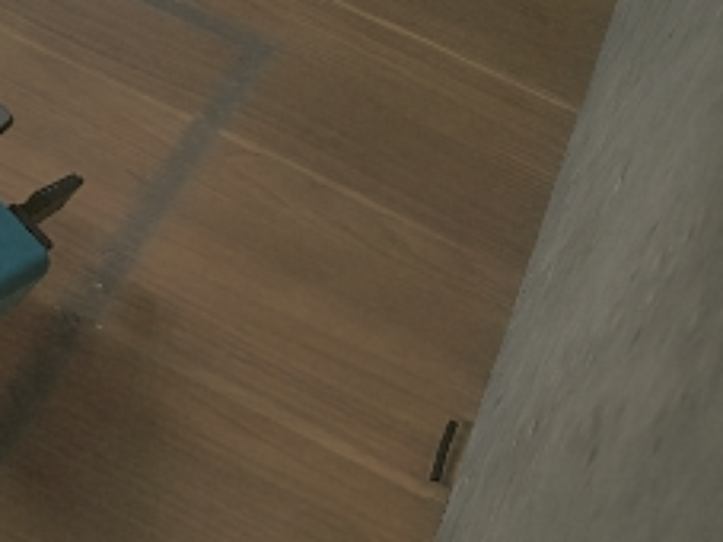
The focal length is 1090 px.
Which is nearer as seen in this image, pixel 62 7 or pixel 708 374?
pixel 708 374

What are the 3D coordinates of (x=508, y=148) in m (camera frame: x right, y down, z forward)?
(0.099, -0.084, 0.774)

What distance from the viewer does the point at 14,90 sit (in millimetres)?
680

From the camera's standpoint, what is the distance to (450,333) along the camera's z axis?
664 mm

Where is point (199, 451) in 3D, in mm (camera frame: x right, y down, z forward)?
(-85, 95, 568)

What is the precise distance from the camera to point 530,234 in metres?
0.731

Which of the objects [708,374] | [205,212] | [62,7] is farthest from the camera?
[62,7]

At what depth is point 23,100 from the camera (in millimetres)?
677

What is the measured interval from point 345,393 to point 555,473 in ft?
0.668

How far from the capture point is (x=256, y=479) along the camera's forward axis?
1.865 feet

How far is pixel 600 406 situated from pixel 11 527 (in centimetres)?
28.4

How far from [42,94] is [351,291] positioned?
9.29 inches

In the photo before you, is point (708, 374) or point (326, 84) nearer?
point (708, 374)

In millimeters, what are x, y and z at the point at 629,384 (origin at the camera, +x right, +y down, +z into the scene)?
(92, 40, 399)

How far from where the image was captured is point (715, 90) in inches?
19.02

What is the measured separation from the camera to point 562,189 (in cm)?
72.8

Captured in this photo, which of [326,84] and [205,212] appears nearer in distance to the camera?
[205,212]

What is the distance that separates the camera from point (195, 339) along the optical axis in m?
0.609

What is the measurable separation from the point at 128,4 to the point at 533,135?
0.298m

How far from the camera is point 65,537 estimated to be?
52.0 cm

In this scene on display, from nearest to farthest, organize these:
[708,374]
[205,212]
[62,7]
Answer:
[708,374]
[205,212]
[62,7]

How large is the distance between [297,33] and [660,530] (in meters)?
0.549

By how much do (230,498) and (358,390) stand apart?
0.103 m
